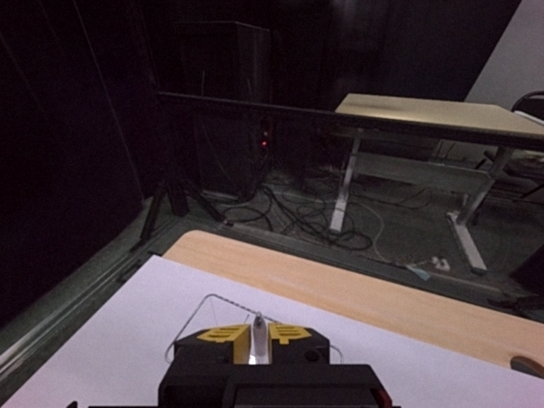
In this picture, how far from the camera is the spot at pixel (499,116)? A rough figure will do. Looking through the camera, the spot at pixel (499,116) is about 99 centimetres away.
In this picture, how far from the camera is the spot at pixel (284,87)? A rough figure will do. Looking through the camera, the spot at pixel (284,87) is about 172 centimetres away.
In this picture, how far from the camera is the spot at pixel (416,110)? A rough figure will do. Looking through the camera, the spot at pixel (416,110) is about 106 centimetres away.
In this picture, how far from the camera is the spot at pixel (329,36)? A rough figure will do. Looking through the camera, the spot at pixel (329,36) is about 159 centimetres away.
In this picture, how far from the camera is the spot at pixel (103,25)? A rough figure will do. Looking through the camera, the spot at pixel (103,25) is about 110 centimetres away.
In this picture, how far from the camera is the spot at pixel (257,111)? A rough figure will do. Looking through the camera, the spot at pixel (257,111) is about 91 centimetres away.
